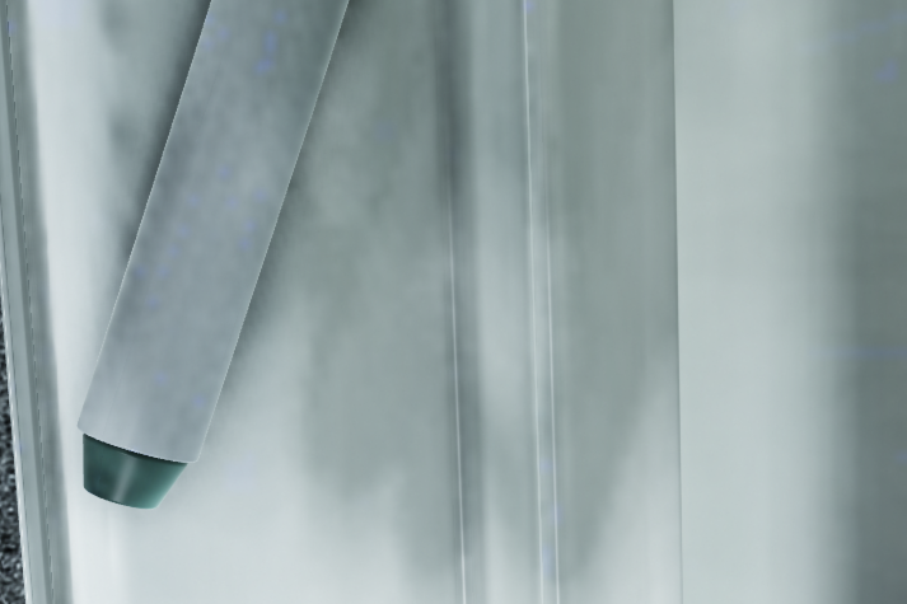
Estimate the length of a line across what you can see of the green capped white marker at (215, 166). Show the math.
True size ≈ 1.8 cm
Edges: (164, 150), (287, 190)
Apparent size = √((287 - 164)² + (190 - 150)²) = 129 px
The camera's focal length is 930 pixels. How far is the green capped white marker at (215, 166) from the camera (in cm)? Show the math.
Distance = focal length · true size / apparent size = 930 · 1.8 / 129 = 13.0 cm
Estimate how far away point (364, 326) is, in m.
0.155
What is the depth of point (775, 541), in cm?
49.6
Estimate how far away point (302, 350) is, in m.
0.152
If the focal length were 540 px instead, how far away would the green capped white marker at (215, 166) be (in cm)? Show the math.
Distance = focal length · true size / apparent size = 540 · 1.8 / 129 = 7.5 cm
